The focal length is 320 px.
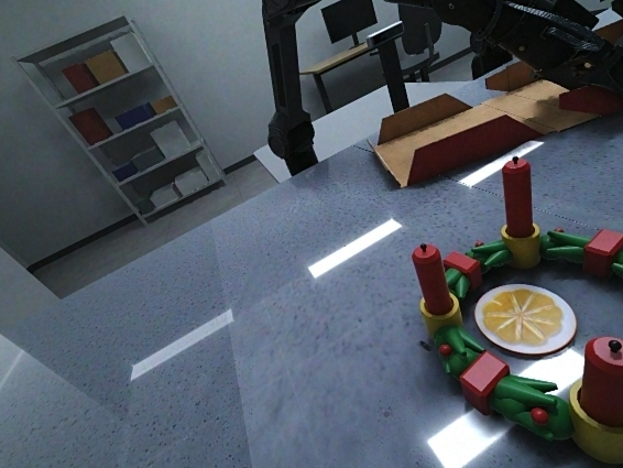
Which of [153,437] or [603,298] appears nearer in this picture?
[603,298]

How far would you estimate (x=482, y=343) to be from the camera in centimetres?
20.1

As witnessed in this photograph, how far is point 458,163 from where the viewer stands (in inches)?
14.90

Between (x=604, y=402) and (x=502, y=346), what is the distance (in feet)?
0.234

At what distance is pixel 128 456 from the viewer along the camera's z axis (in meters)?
0.241

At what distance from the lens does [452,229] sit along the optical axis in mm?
298

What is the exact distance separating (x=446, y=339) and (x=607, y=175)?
0.234 meters

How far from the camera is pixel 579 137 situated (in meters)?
0.336

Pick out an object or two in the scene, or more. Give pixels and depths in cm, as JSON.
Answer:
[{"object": "wreath", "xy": [613, 254], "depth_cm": 18.9}, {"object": "orange slice", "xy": [528, 311], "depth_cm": 20.1}, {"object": "candle", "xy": [608, 380], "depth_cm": 11.2}]

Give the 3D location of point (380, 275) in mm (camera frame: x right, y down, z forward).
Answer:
(63, 38, 287)

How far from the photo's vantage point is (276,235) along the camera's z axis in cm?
42.7

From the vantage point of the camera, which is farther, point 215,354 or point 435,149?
point 435,149

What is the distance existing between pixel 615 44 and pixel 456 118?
0.216 metres

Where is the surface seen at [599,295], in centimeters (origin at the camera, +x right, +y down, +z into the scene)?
(18.3, 3.9, 19.5)

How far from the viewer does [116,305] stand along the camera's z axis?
44.4 cm

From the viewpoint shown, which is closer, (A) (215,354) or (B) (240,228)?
(A) (215,354)

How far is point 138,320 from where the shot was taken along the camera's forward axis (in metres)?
0.389

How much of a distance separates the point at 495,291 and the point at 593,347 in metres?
0.111
